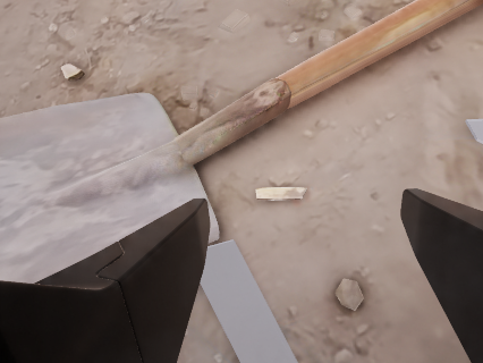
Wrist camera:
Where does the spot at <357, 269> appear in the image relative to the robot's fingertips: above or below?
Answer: below
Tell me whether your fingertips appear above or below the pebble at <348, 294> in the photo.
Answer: above
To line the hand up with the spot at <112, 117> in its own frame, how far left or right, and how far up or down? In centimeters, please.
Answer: left by 20 centimeters; down by 4 centimeters
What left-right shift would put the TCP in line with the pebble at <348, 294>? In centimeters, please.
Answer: right by 6 centimeters
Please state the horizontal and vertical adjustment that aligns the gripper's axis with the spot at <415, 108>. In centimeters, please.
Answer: right by 15 centimeters; down by 3 centimeters
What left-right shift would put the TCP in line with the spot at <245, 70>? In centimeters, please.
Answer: left by 5 centimeters
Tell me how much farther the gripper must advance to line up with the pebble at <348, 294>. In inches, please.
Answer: approximately 6 inches
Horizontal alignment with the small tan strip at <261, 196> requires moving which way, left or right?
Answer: left
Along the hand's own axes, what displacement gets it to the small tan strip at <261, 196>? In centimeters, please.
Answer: left by 2 centimeters; down by 11 centimeters; forward by 24 centimeters
